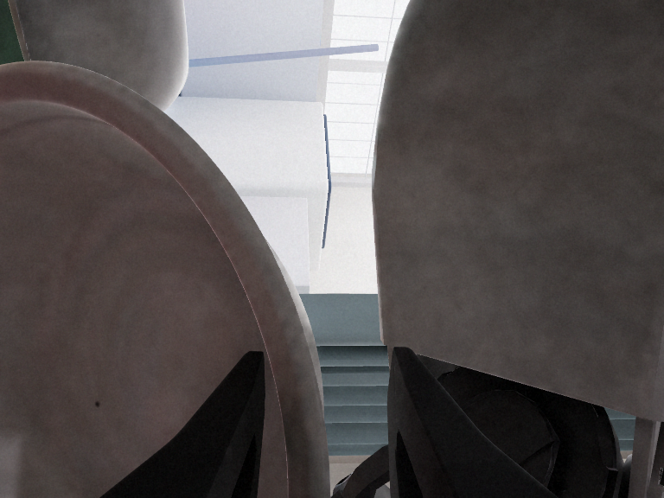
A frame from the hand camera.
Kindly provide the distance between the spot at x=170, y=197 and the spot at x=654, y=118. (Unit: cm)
11.4 cm
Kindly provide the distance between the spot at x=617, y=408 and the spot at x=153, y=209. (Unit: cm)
13.1 cm
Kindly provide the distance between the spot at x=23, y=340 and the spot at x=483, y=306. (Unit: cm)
13.1 cm
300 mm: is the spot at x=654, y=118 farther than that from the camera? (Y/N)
N
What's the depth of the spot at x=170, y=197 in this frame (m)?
0.146 m
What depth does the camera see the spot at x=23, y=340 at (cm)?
17.0 cm
